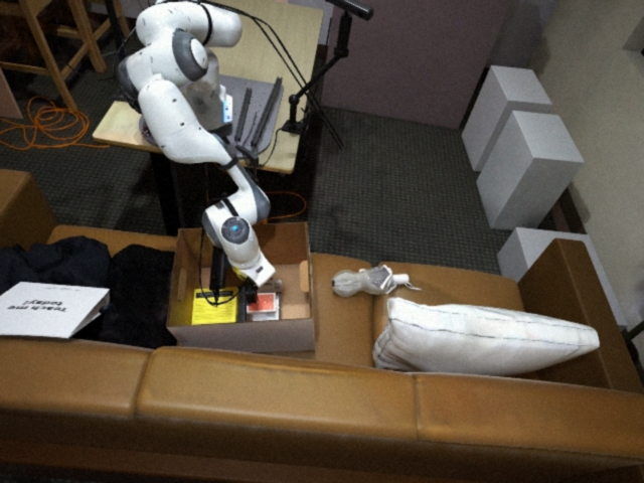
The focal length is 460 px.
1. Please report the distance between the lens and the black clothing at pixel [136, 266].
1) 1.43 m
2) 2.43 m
1) 1.43 m
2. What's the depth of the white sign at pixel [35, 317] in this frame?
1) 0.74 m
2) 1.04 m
2) 1.04 m
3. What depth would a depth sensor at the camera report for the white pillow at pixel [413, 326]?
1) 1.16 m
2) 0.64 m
1) 1.16 m
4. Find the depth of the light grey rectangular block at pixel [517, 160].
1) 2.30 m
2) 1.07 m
1) 2.30 m
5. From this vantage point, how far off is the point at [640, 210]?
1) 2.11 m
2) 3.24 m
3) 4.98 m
1) 2.11 m
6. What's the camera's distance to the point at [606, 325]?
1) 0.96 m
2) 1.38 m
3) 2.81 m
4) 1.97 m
2) 1.38 m
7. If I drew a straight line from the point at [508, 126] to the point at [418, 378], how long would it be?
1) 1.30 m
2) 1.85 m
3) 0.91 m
2) 1.85 m
